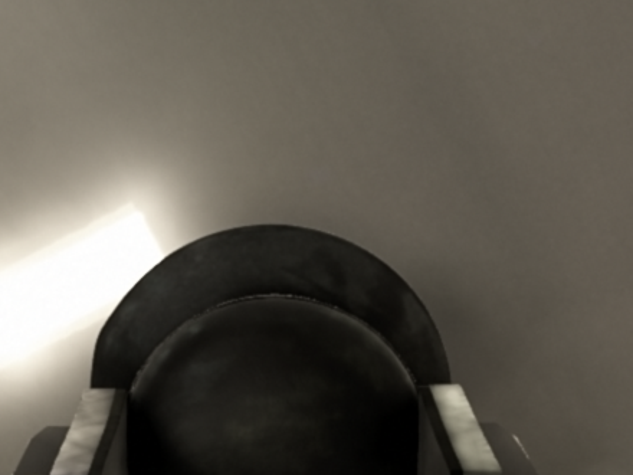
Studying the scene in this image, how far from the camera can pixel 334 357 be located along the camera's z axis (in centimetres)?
17.7

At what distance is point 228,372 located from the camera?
0.175m

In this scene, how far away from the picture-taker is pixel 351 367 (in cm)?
17.7

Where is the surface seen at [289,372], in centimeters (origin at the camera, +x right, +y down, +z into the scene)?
(-0.4, 1.9, 17.5)

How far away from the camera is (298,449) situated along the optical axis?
176 mm

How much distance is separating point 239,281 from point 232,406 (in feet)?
0.084

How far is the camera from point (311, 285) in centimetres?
19.4

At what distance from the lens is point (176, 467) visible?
0.582ft

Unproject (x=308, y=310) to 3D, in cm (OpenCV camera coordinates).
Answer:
(-0.1, 1.1, 17.9)

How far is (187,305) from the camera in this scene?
0.194 m

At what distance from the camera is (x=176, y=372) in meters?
0.177

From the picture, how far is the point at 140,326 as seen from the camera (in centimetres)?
19.6

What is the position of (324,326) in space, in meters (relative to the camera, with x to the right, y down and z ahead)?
(0.001, 0.013, 0.178)

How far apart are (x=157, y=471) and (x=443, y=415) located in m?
0.042
